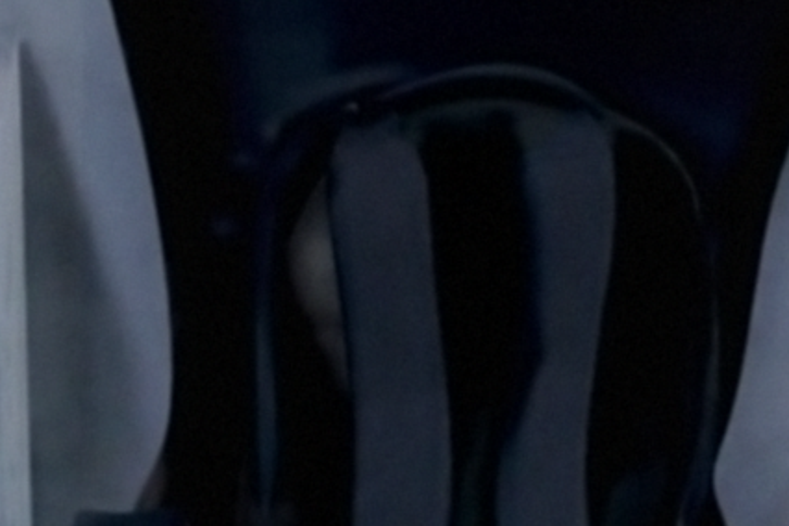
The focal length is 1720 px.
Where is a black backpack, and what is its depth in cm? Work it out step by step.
Position in the image: (530, 482)
Edge pixels: (254, 387), (714, 441)
Span in pixels = sqrt((714 - 254)^2 + (441 - 387)^2) = 463 px
Real span: about 33.4 cm
Depth = focal length * real span / span in pixels = 1720 * 33.4 / 463 = 124.1 cm
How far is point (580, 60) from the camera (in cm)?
122.7
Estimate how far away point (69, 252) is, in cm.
145.9
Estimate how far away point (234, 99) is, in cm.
121.5
